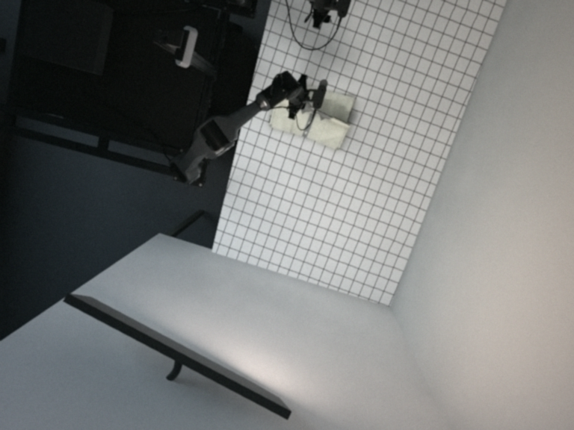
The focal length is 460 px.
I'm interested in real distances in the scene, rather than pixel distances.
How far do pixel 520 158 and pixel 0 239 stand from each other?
102.17 inches

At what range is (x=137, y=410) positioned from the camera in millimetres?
775

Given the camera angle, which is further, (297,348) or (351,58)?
(351,58)

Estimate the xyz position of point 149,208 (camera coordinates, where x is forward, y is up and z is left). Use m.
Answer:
(2.491, 0.034, 0.738)

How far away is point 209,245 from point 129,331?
172.9 cm

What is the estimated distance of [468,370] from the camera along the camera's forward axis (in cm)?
103.0

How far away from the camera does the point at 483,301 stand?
1062mm

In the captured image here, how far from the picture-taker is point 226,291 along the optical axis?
1.405 metres

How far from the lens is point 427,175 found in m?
1.663

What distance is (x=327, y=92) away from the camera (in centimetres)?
161.9

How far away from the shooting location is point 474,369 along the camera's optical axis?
1.007 meters

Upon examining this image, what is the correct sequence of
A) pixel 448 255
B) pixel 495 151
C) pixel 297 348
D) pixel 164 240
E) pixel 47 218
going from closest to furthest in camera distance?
pixel 297 348
pixel 495 151
pixel 448 255
pixel 164 240
pixel 47 218

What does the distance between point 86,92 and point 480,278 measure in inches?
57.25

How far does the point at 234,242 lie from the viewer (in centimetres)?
173.3

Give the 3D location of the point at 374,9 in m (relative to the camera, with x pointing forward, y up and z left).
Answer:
(1.574, 0.700, -0.299)

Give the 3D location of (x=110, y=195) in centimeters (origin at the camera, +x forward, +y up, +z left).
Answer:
(248.7, 10.2, 95.0)

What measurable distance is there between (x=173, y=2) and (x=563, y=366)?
1565mm

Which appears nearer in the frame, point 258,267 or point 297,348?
point 297,348

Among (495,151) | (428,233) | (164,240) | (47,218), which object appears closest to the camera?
(495,151)

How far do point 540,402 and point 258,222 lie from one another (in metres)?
1.123

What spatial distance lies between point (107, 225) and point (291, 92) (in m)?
1.608

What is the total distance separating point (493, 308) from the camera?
1.007m

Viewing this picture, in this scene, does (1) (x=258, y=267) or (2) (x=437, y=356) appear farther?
(1) (x=258, y=267)
